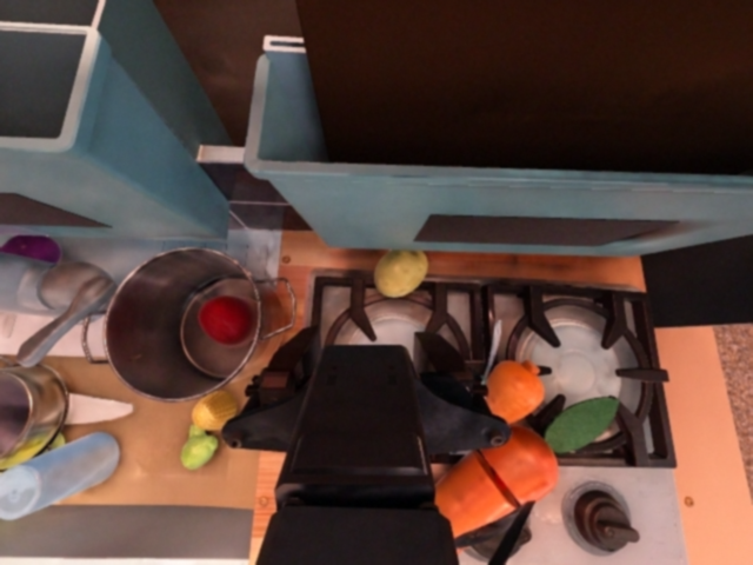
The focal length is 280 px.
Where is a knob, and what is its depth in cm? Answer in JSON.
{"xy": [606, 536], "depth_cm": 18.3}
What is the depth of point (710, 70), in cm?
9.1
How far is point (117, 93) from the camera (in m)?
0.10
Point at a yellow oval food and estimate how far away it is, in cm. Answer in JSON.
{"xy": [405, 276], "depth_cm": 19.4}
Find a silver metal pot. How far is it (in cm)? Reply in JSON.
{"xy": [166, 333], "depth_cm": 21.6}
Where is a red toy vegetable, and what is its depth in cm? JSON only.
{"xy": [233, 323], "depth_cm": 19.5}
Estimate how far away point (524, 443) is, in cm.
16.9
